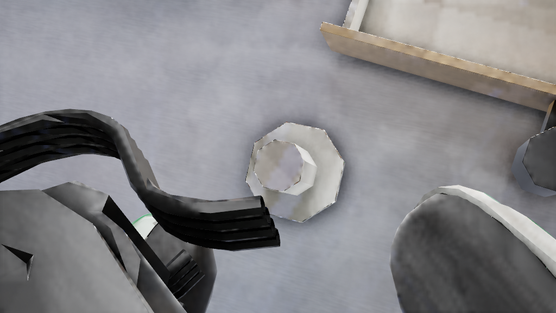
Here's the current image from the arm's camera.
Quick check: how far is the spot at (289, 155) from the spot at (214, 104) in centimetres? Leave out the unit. 6.7
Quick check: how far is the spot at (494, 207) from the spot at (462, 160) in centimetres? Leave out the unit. 14.1
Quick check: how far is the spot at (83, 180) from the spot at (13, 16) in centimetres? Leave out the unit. 9.5
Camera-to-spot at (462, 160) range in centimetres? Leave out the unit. 23.4
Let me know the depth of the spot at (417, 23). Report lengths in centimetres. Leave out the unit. 23.7
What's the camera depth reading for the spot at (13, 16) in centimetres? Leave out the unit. 29.6
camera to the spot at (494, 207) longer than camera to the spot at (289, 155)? No
